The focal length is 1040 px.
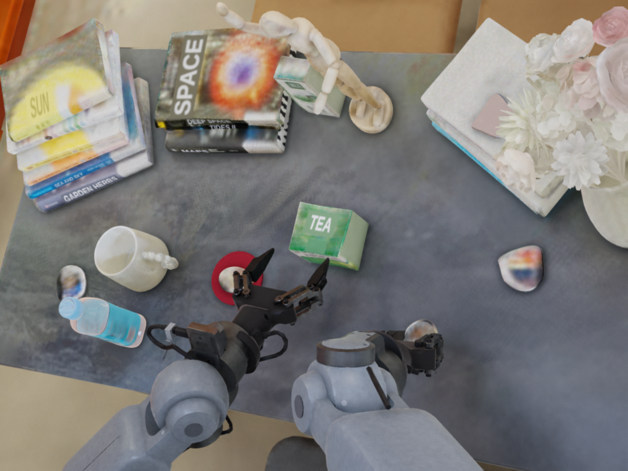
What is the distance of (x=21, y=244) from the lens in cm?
181.4

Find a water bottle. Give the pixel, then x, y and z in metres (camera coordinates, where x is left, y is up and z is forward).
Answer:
[102, 317], at (0.315, -0.122, 1.549)

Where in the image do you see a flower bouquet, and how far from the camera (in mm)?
[591, 76], 1076 mm

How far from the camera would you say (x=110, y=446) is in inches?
50.10

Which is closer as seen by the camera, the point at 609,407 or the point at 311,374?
the point at 311,374

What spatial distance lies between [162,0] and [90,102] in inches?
48.12

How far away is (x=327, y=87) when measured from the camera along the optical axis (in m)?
1.34

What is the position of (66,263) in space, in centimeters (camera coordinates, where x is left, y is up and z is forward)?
(41.9, -4.7, 176.0)

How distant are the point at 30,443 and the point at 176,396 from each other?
1.53 metres

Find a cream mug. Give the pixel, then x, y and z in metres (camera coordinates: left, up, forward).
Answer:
(140, 250), at (0.268, -0.024, 1.602)

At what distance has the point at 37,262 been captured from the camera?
70.35 inches

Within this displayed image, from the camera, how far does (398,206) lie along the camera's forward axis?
1527 millimetres

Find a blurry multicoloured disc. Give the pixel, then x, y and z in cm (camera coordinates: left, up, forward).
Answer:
(68, 278), at (41.0, -7.2, 174.1)

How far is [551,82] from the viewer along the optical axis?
117.6 centimetres

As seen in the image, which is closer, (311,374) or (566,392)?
(311,374)

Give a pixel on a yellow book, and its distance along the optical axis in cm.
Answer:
(74, 82), 171.8 cm

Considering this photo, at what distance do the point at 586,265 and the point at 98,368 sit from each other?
78.4 cm

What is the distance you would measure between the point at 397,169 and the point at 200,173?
1.128 feet

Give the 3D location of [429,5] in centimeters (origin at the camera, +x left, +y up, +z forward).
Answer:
(-21.7, 43.4, 195.7)

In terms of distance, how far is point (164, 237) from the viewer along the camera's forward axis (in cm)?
169.0

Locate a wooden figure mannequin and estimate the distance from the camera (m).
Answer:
(297,32), 1.346 m

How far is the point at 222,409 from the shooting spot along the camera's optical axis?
124.7 cm

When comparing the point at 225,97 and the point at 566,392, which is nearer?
the point at 566,392
